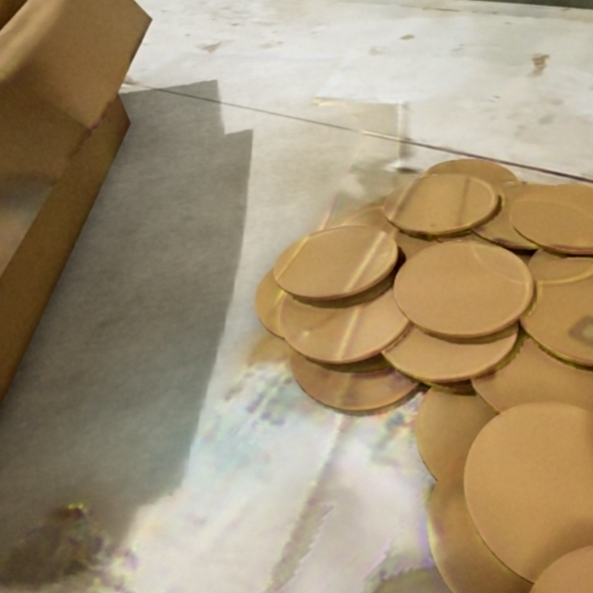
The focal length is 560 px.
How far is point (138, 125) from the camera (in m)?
0.393
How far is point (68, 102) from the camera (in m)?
0.244
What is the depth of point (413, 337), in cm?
22.1
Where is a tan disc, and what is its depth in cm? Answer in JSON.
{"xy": [476, 271], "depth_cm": 23.7}
